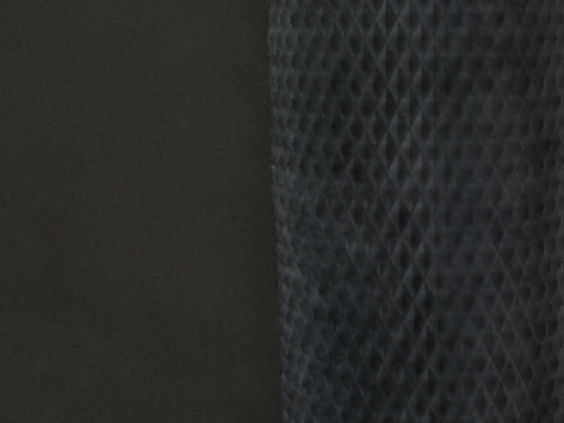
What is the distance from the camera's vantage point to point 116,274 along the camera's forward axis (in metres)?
0.142

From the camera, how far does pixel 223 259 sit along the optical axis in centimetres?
14.0

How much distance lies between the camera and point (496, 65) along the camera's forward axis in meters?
0.075

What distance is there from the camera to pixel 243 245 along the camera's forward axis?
5.49 inches

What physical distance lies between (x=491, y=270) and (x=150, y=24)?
72 millimetres

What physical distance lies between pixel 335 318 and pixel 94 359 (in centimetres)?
7.2

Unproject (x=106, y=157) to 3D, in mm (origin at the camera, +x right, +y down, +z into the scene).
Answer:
(-23, -7, 140)

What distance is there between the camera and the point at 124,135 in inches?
5.46

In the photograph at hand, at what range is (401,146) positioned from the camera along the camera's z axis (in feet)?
0.248

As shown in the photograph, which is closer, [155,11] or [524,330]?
[524,330]

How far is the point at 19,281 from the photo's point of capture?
0.474 ft

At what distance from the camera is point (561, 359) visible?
3.27 inches

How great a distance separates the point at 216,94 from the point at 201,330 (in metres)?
0.032

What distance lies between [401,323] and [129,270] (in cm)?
7.0

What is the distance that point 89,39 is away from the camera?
0.449ft

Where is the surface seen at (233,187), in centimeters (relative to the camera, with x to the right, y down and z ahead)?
(-0.6, -0.3, 13.8)

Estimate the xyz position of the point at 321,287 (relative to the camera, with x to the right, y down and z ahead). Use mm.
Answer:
(3, 6, 81)
